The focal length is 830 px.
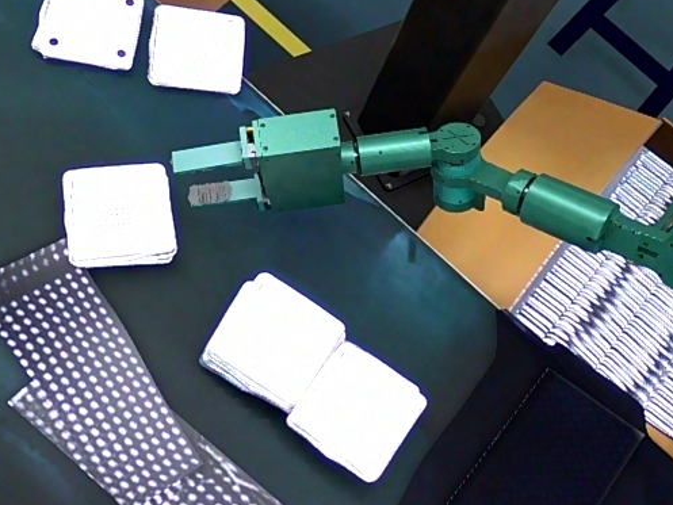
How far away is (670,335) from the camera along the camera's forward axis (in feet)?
4.431

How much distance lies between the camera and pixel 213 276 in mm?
1022

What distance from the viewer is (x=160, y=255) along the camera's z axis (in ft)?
3.195

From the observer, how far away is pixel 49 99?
3.477 feet

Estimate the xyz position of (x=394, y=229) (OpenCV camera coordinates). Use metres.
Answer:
(0.077, -0.030, 1.097)

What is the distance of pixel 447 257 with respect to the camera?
1317mm

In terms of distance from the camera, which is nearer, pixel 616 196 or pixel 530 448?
pixel 530 448

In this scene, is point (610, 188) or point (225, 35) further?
point (610, 188)

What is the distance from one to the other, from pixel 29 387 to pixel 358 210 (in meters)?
0.454

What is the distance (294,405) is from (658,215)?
2.733ft

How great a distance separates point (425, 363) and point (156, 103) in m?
0.482

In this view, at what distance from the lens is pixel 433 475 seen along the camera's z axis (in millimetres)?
987

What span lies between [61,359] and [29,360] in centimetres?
3.5

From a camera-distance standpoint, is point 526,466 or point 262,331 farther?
point 526,466

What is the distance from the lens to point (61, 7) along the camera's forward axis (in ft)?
3.559

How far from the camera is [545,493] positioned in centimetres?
99.9

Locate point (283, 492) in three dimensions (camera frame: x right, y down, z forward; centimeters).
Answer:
(-6.0, 27.4, 94.8)
